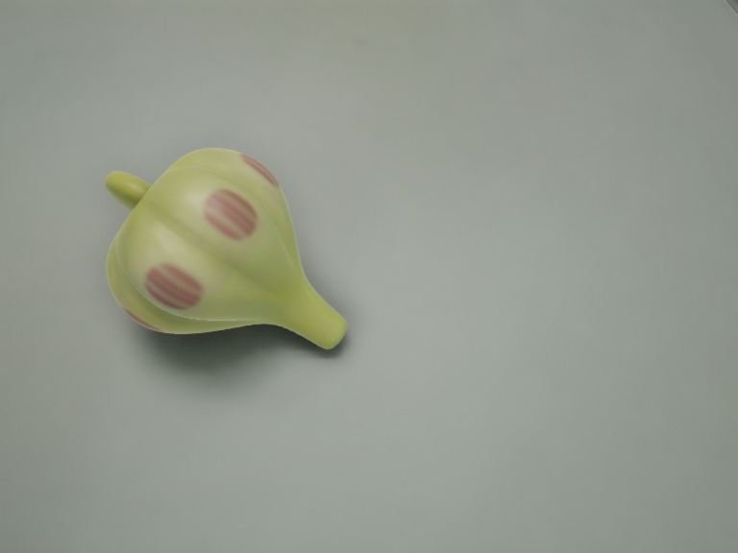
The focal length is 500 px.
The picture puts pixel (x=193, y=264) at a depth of 13 centimeters.
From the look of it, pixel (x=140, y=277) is 13 centimeters from the camera.
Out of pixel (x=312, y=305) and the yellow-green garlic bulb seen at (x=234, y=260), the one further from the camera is pixel (x=312, y=305).
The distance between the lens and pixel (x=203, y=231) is 13 centimeters.
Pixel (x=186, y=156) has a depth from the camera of 14 centimeters.
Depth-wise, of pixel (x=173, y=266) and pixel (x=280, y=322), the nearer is pixel (x=173, y=266).
